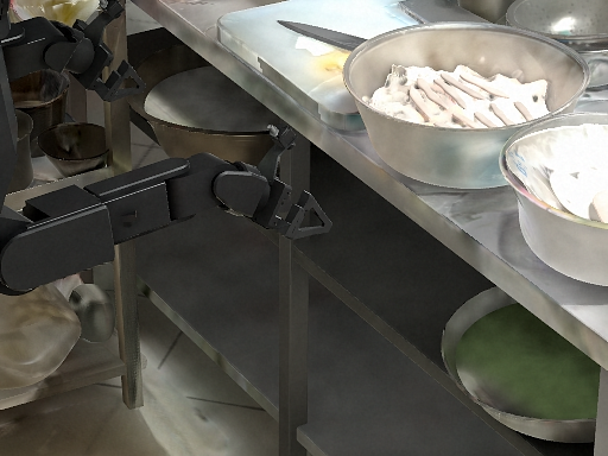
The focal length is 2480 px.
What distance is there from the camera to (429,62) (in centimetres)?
368.9

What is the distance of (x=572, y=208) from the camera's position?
334.5 centimetres

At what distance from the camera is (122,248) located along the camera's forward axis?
4.363 m

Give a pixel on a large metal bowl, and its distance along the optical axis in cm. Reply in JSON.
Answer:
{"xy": [581, 240], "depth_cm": 319.3}

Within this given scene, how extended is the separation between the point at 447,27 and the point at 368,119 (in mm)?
278

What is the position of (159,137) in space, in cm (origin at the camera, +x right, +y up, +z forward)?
(-24.2, 15.2, 415.1)

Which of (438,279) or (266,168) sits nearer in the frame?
(266,168)

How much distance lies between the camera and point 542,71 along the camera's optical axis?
3650 mm

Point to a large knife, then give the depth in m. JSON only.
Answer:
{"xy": [316, 32], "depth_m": 3.870}

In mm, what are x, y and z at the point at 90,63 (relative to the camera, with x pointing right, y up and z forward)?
(-326, 251, 3785)

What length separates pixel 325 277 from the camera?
3.901 meters

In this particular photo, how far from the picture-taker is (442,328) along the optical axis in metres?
3.754

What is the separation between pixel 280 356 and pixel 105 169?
473mm

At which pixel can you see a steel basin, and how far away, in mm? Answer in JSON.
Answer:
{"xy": [581, 428], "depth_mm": 3422}

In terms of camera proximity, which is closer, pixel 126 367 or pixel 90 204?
pixel 90 204

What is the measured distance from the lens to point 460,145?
11.185 ft

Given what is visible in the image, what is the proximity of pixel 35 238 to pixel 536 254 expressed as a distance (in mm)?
665

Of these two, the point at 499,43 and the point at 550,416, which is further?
the point at 499,43

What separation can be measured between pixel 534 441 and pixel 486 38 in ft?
2.023

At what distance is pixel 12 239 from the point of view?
124.17 inches
